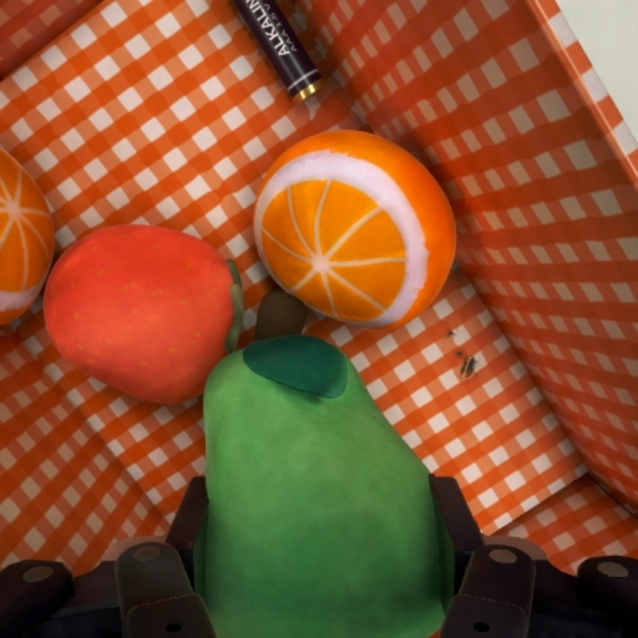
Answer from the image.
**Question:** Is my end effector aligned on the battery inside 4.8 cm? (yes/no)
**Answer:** No.

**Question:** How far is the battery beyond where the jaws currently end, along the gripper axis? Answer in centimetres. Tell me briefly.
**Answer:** Roughly 3.5 cm.

